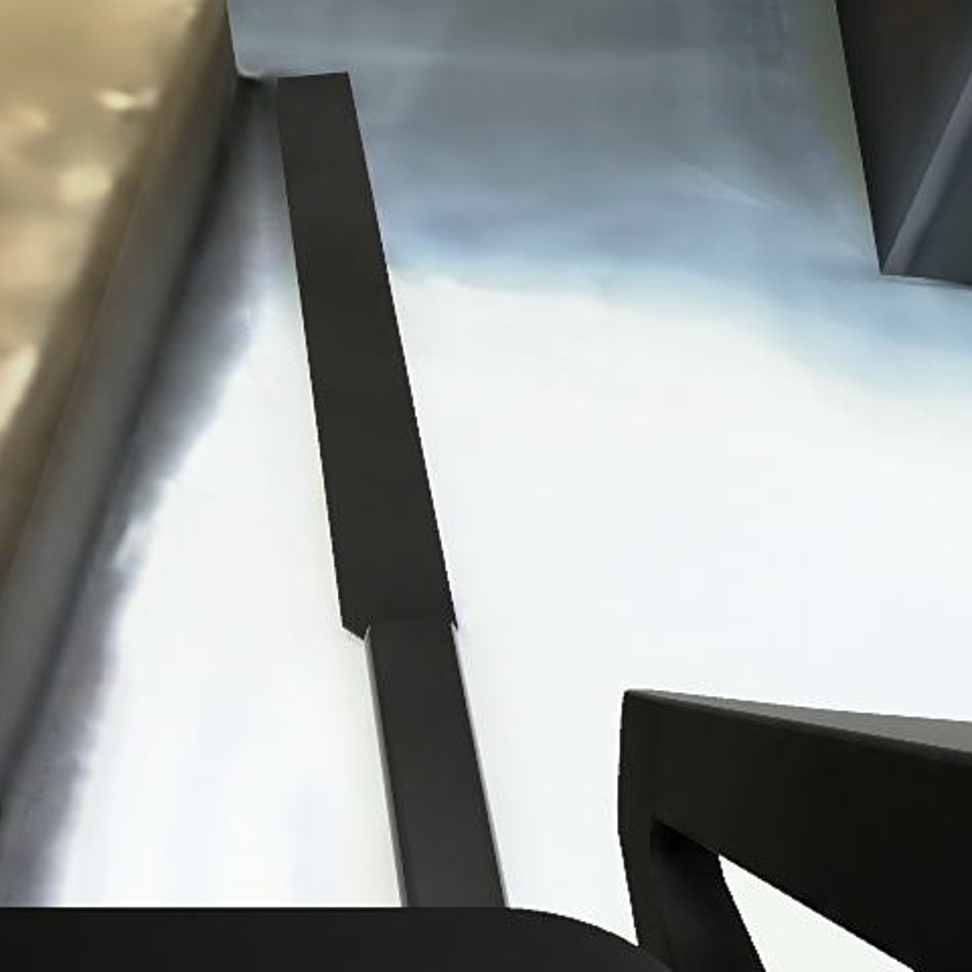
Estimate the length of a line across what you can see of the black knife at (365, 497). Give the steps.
Physical size ≈ 2.4 cm
Endpoints: (326, 505), (428, 485)
Size in pixels = √((428 − 326)² + (505 − 485)²) = 104 px
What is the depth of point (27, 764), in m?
0.211
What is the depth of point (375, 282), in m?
0.293
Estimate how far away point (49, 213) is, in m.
0.253
